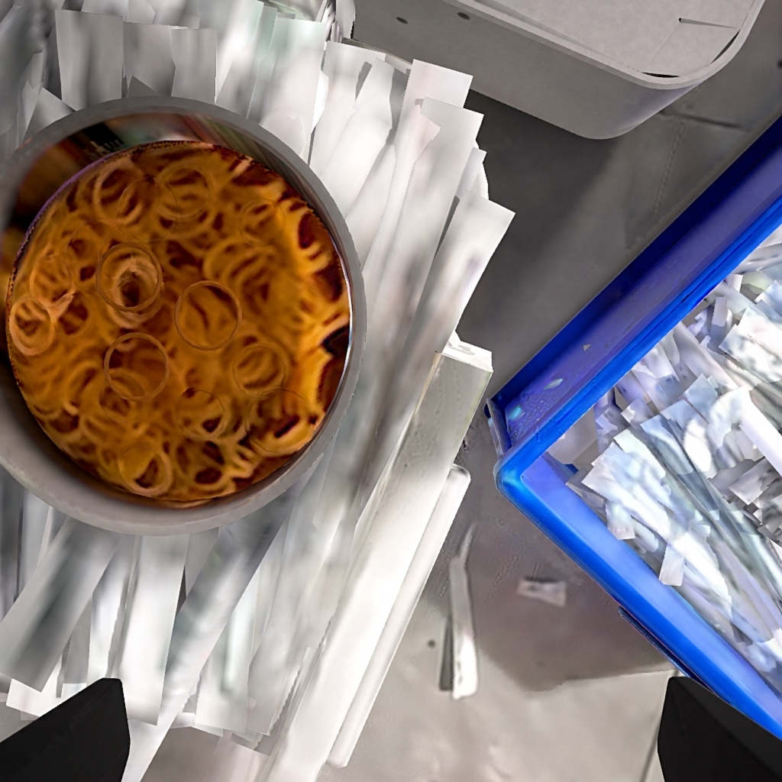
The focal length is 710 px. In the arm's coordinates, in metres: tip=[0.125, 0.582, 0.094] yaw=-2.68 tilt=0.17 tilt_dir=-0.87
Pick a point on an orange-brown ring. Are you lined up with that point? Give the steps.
Orange-brown ring: at (158, 266)
Spot straight below the gripper: (422, 422)
Offset right in the image ≈ -0.081 m
Offset up in the image ≈ 0.062 m
Image right, in the arm's axes = (cos(yaw), sin(yaw)) = (cos(-2.68), sin(-2.68)) = (-0.895, -0.445)
Image up, in the arm's axes = (-sin(yaw), cos(yaw)) = (0.445, -0.895)
Move = offset right × image right + offset up × image up = -0.081 × (-0.895, -0.445) + 0.062 × (0.445, -0.895) = (0.100, -0.019) m
Target = tip + move = (0.125, 0.582) + (0.100, -0.019) = (0.225, 0.563) m
Distance to move = √(0.100² + (-0.019)²) = 0.102 m
Lined up (within 0.02 m)? 0.102 ≥ 0.02, so no
